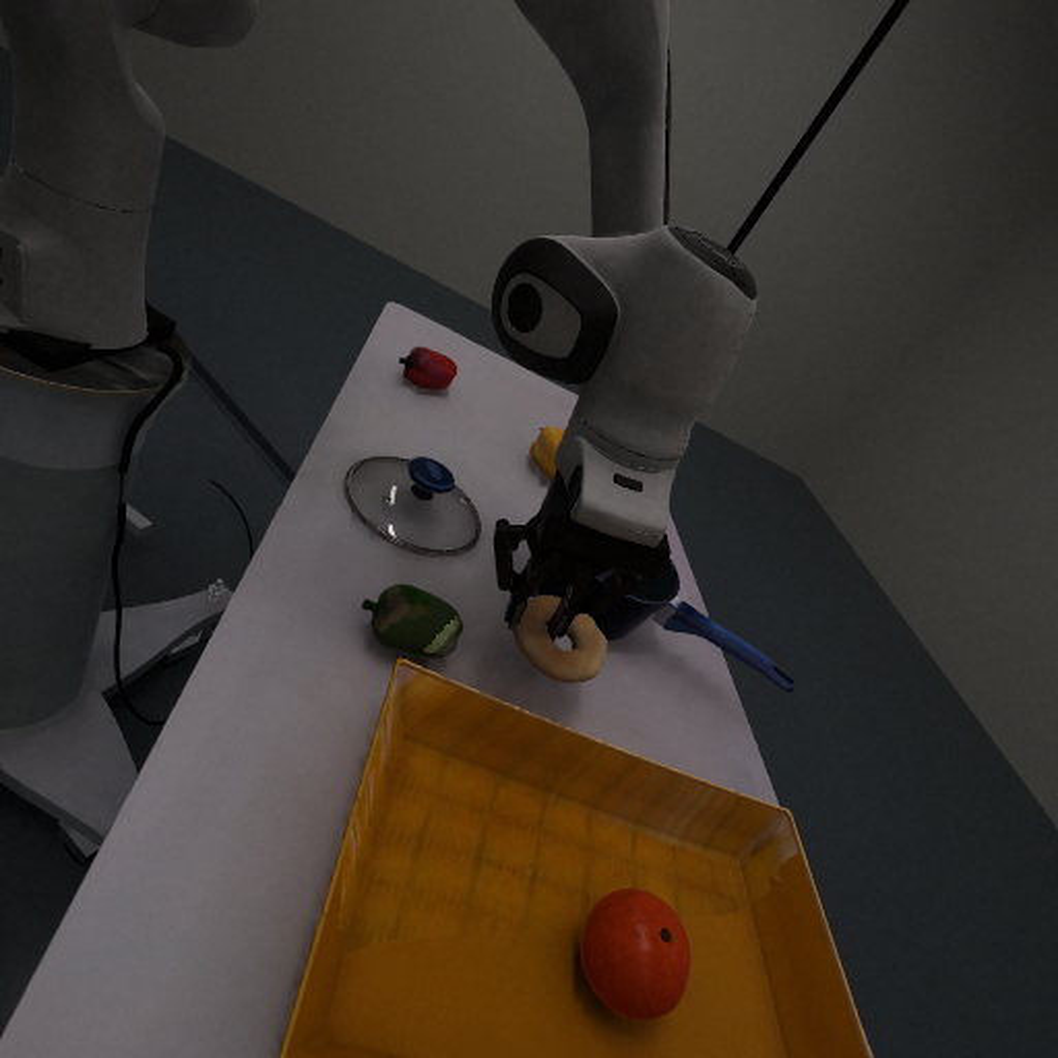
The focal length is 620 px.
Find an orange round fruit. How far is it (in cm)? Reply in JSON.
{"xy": [637, 982], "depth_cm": 38.1}
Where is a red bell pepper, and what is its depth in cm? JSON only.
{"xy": [430, 377], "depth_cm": 94.1}
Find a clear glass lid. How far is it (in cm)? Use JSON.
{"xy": [387, 499], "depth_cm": 68.7}
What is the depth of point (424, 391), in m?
0.973
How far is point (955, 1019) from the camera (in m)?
1.572
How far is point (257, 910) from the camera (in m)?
0.360
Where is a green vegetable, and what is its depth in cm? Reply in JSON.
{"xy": [410, 620], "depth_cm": 52.4}
